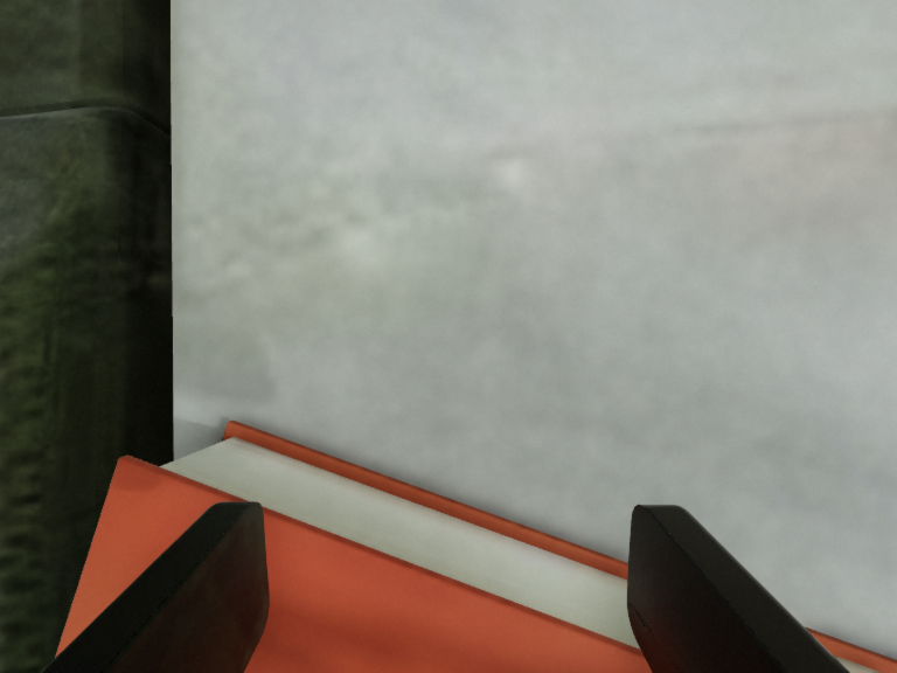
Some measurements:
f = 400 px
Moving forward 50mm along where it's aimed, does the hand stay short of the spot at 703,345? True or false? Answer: True.
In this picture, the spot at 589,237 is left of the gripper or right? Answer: Right.
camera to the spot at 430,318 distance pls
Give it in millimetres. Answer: About 131mm.
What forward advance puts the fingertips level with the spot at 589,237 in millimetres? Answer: About 70mm.
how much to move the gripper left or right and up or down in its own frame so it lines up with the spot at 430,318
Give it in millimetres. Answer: 6mm to the left / 31mm up.
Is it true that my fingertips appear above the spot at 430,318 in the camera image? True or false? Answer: False.
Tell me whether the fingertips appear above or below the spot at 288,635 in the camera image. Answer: Above.
